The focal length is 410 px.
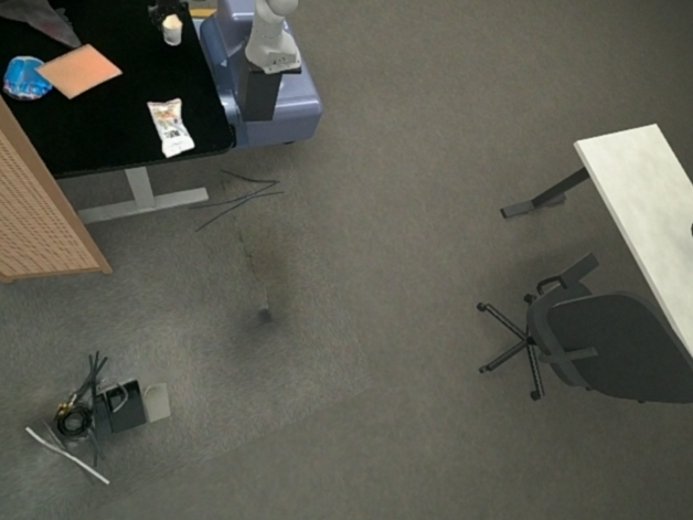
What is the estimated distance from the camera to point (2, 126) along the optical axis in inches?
35.30

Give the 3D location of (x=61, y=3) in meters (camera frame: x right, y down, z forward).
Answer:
(-1.028, -0.924, 1.487)

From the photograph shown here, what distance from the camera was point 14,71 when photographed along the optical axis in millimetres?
1335

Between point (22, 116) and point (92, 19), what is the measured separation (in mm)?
469

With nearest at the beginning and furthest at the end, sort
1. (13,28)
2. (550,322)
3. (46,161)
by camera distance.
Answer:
(46,161), (13,28), (550,322)

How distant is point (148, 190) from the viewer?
1914 millimetres

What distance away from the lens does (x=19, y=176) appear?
1104 mm

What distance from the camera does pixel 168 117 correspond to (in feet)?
4.731

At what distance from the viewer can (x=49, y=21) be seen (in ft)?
4.668

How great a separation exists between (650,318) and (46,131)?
2.111 meters

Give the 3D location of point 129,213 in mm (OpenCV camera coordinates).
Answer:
(-1069, -229, 2036)

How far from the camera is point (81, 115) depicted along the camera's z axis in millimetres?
1382

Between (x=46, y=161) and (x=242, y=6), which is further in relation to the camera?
(x=242, y=6)

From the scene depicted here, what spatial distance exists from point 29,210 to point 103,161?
26.2 cm

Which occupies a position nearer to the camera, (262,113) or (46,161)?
(46,161)

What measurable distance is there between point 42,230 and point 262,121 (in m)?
1.049

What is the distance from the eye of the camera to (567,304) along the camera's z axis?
174.8cm
